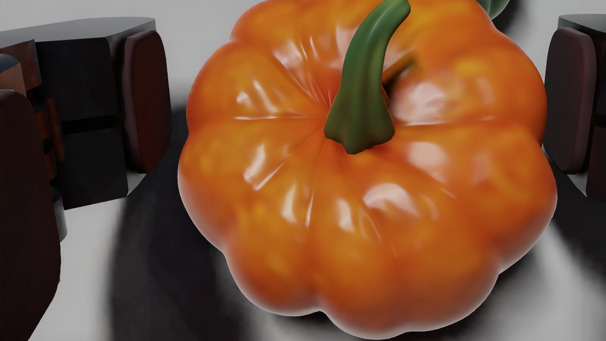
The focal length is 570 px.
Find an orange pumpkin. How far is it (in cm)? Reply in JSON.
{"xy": [372, 101], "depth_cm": 10.0}
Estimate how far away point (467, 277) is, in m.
0.102
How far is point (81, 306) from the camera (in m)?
0.149
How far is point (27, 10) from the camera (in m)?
0.202
